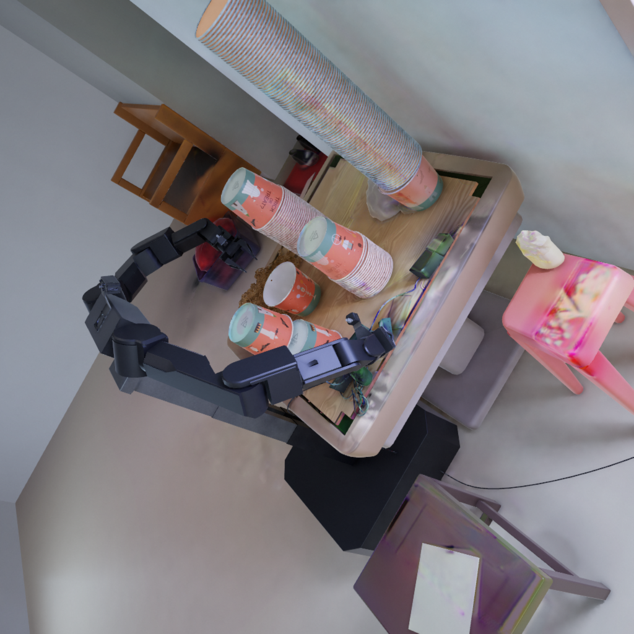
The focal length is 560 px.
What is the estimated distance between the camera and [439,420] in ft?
6.885

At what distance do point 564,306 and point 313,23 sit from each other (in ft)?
3.258

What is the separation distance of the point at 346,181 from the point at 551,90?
976mm

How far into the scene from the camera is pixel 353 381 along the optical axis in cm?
163.6

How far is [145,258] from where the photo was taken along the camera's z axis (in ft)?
6.730

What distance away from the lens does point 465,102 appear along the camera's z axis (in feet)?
4.751

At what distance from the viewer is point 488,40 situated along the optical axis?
113.8cm

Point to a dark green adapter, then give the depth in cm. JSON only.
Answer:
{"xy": [423, 266], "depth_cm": 154.9}

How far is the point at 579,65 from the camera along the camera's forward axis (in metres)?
1.058

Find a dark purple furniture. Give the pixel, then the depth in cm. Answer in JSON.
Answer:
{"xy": [426, 503], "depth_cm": 167.8}

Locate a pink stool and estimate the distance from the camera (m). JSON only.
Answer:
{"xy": [553, 332], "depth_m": 1.438}

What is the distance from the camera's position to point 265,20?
48.90 inches

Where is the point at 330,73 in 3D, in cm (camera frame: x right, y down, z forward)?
(3.4, -59.4, 136.7)

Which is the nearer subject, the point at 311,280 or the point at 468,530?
the point at 468,530

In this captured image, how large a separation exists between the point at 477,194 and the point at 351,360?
638mm

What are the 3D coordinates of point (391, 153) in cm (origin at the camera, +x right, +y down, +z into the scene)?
(20.2, -44.3, 152.2)

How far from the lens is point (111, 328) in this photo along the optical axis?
1.509 metres

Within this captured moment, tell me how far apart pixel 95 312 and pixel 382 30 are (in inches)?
43.54

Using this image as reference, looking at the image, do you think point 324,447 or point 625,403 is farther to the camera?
point 324,447
